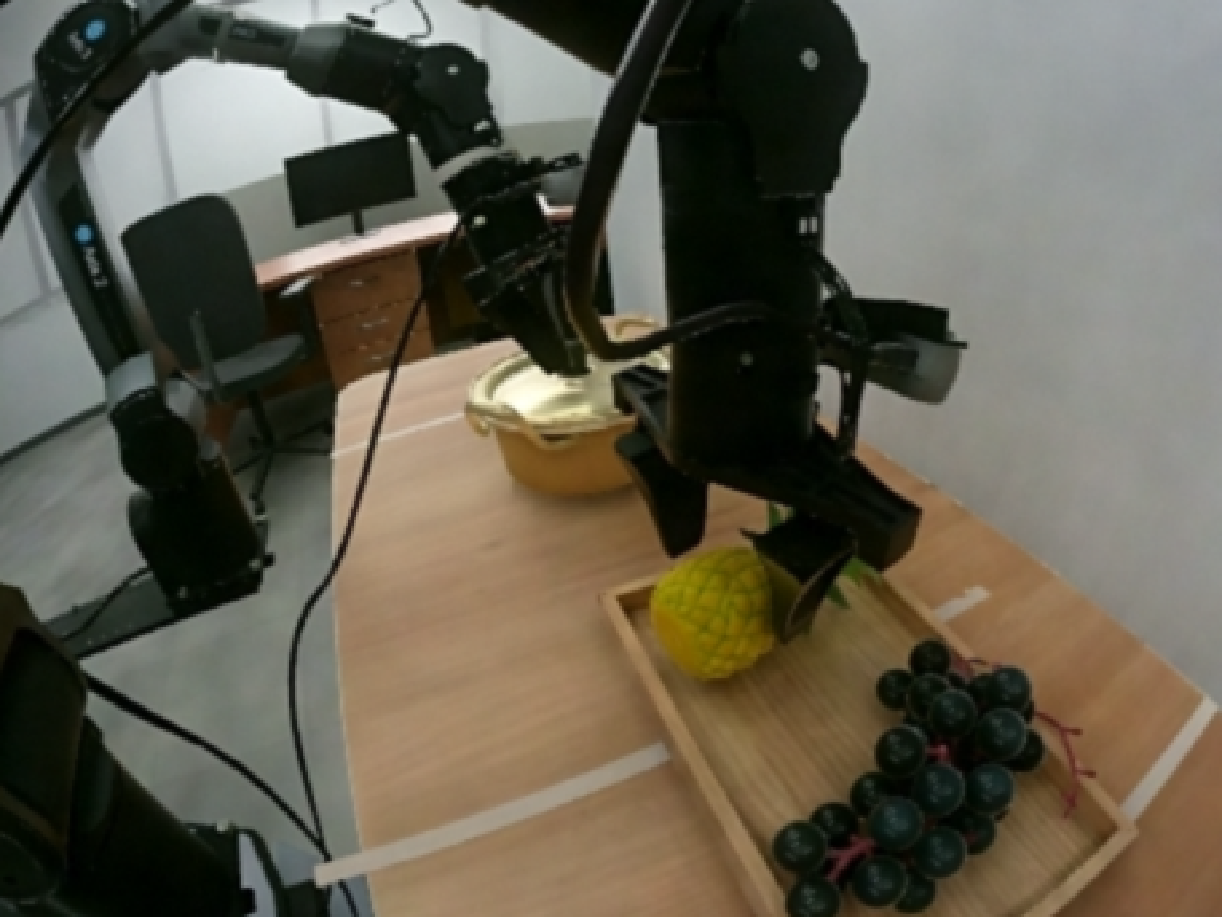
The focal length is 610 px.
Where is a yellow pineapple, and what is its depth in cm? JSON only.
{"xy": [703, 639], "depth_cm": 26.9}
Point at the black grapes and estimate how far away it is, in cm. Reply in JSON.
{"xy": [915, 811], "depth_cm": 19.2}
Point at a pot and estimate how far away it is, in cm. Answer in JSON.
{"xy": [534, 451], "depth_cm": 43.0}
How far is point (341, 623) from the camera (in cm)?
35.6
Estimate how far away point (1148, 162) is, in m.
0.208
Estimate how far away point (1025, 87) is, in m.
0.249
